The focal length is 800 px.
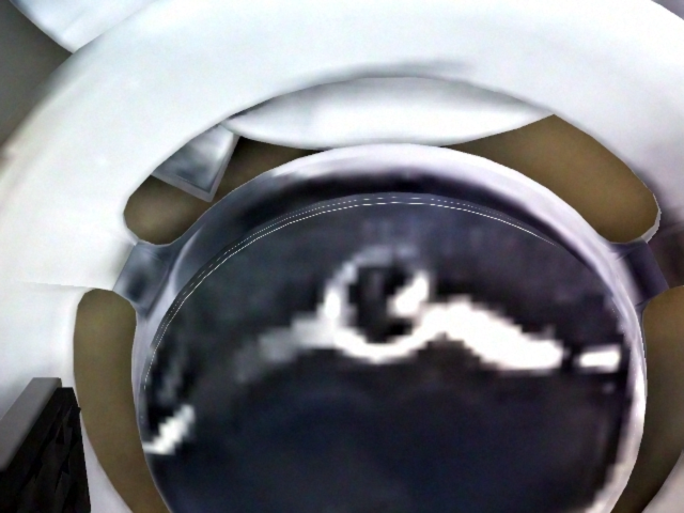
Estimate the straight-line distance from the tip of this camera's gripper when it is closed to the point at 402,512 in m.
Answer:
0.012

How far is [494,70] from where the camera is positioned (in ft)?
0.350

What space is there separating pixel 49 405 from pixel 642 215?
0.098 m

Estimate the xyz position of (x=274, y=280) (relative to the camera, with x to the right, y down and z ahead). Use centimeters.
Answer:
(-0.9, 0.3, 10.9)

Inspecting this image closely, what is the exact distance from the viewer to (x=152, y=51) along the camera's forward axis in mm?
98

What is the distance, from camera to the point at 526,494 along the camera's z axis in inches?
4.80

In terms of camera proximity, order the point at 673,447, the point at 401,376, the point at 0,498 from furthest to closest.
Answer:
the point at 673,447 → the point at 401,376 → the point at 0,498

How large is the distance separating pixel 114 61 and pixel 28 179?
2.1cm

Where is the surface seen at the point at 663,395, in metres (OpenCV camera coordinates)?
(0.057, 0.025, 0.142)

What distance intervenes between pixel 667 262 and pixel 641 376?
0.69 inches

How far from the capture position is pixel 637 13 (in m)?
0.093

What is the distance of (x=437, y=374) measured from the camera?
11.3 centimetres

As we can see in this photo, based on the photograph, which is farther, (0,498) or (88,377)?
(88,377)

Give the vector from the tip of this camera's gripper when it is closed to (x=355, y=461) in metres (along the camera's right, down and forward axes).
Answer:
(-0.005, 0.002, 0.001)

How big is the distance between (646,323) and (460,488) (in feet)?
0.150

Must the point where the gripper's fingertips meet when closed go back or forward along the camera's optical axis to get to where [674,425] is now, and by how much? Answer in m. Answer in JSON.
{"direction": "forward", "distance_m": 0.025}

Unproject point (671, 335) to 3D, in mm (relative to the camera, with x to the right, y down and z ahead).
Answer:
(57, 14, 139)

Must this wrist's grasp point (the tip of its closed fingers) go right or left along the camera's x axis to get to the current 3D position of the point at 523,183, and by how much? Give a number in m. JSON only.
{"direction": "right", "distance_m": 0.019}

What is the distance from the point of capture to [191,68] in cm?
10.3

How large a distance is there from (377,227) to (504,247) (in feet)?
0.057

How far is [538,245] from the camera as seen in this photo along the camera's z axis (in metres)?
0.108

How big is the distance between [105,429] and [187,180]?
0.059 m

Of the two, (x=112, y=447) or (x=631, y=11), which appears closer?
(x=631, y=11)

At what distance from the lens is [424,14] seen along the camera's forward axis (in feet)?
0.326

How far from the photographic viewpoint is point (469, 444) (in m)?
0.118

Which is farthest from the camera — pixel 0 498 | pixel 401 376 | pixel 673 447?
pixel 673 447
